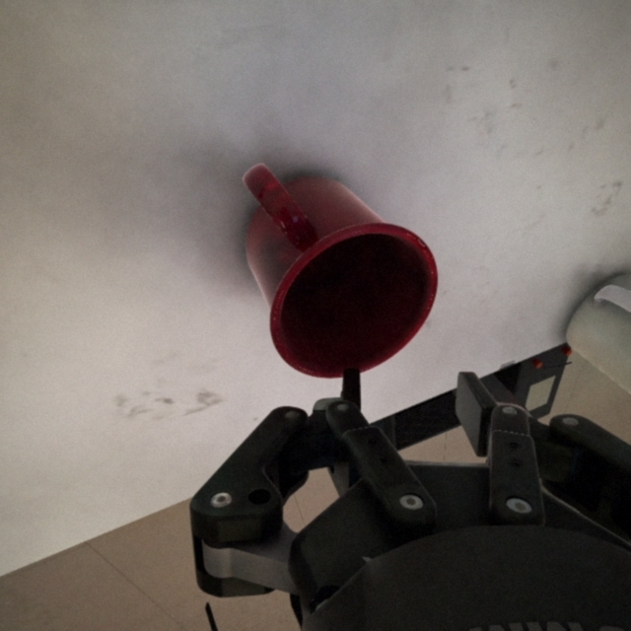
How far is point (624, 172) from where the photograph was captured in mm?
375

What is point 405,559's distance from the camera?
7.1 centimetres

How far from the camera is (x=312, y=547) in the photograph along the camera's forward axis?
10.0 cm

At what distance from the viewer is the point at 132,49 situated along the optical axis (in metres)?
0.209

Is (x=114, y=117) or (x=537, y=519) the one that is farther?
(x=114, y=117)

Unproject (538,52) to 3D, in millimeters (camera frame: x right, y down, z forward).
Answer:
(147, -173, 283)

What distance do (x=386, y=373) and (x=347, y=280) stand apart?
0.452 feet

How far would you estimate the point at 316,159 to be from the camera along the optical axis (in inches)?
10.71

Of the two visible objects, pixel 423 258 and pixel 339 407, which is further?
pixel 423 258

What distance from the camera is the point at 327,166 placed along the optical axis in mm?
277

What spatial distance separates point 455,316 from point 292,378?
6.51 inches

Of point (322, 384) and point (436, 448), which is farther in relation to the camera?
point (436, 448)

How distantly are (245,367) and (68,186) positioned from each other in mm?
180

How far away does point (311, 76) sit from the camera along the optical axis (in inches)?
9.58

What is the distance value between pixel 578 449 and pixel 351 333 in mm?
158

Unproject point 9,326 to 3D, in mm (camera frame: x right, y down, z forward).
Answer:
(-188, 7, 265)

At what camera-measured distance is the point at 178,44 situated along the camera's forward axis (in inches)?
8.42
